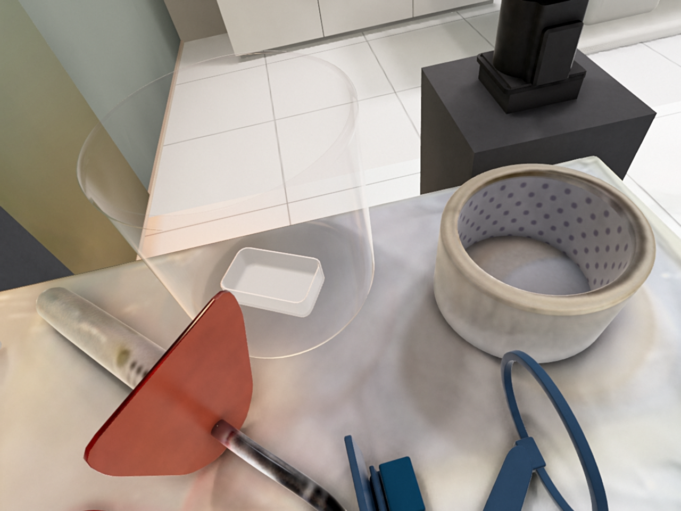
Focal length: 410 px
Q: How far does the blue ring holder seen at (501, 494) sit from the beige tape roll seen at (472, 307)? Use a full sentence.
A: distance from the beige tape roll seen at (472, 307) to the blue ring holder seen at (501, 494) is roughly 75 mm
Q: Not the pixel distance, the real one: how far is pixel (192, 341) from the curing light seen at (208, 410)? Use a full sentence.
A: Measured point to point, pixel (192, 341) and the curing light seen at (208, 410) are 43 mm apart.
Q: Could you check if the beige tape roll seen at (472, 307) is closer to the camera than 400 mm?
A: Yes
Q: I'd like the distance from the camera to pixel (104, 430). Use a full sentence.
A: The picture puts pixel (104, 430) at a depth of 121 mm.
Q: Work out how far pixel (444, 285) is from pixel (454, 88). Use a full sentence.
A: Pixel (444, 285) and pixel (454, 88) are 237 mm apart.
Q: what depth is the curing light seen at (208, 410) at
Use a full sentence.
A: Relative to the camera, the curing light seen at (208, 410) sits at a depth of 167 mm.
Q: The blue ring holder seen at (501, 494) — depth? Use a full sentence.
A: In camera coordinates, the blue ring holder seen at (501, 494) has a depth of 162 mm.
